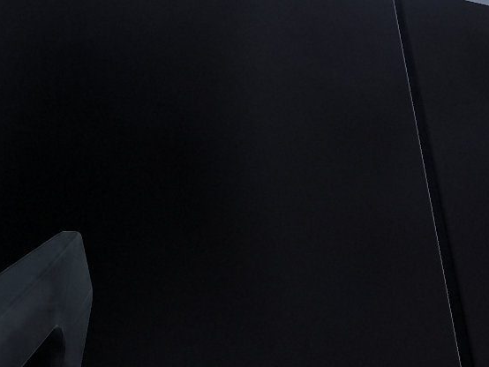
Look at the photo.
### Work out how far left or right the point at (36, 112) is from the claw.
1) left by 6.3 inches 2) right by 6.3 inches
1)

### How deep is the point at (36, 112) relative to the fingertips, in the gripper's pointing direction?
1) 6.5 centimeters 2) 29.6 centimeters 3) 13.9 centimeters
2)

